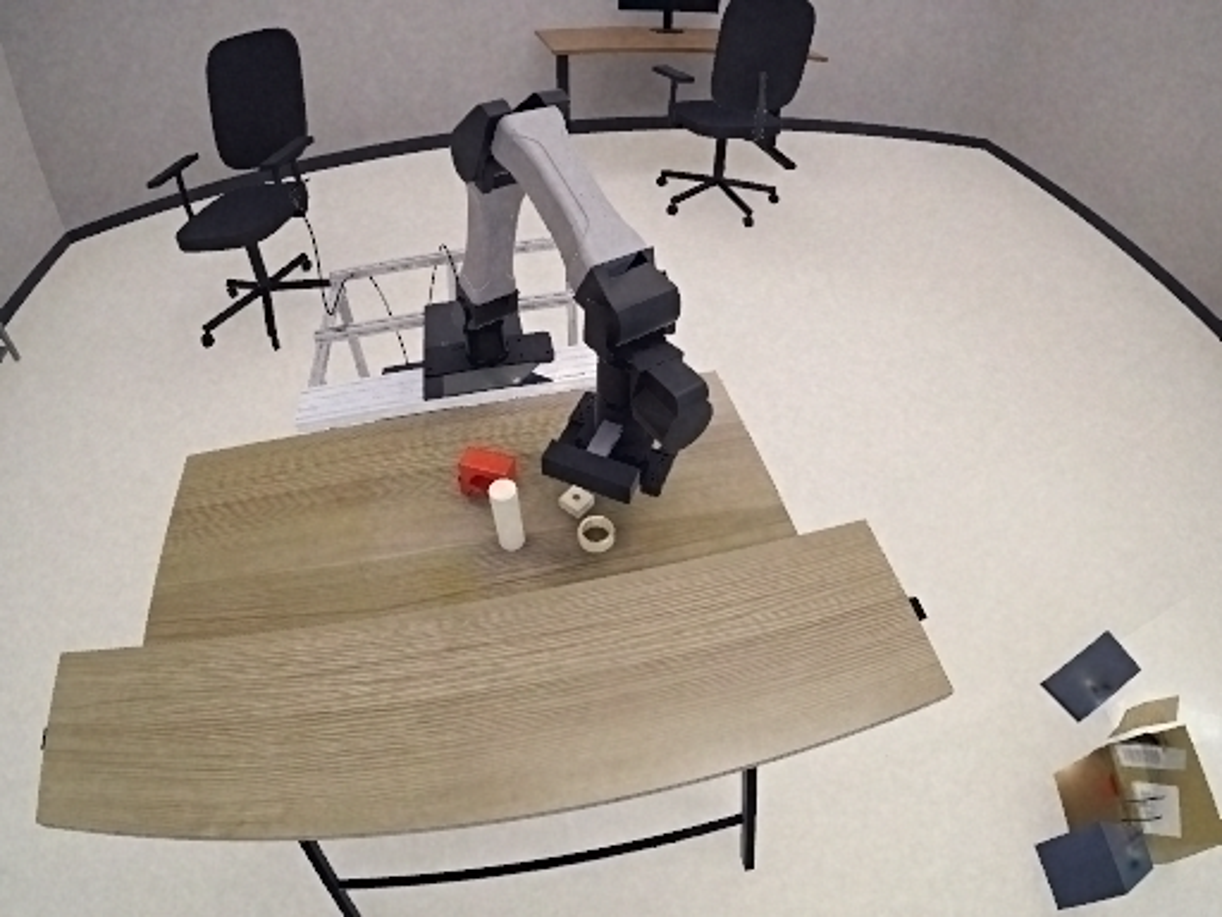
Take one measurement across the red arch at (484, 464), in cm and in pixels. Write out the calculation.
True span ≈ 6.6 cm
Edge pixels: (458, 464), (514, 464)
Span in pixels = 514 - 458 = 56 px
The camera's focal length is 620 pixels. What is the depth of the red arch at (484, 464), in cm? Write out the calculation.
Depth = focal length × true span / span in pixels = 620 × 6.6 / 56 = 73.1 cm
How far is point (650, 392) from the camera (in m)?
0.54
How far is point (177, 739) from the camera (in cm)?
38.8
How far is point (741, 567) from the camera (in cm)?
52.1
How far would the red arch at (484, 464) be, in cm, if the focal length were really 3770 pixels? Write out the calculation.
Depth = focal length × true span / span in pixels = 3770 × 6.6 / 56 = 444.3 cm
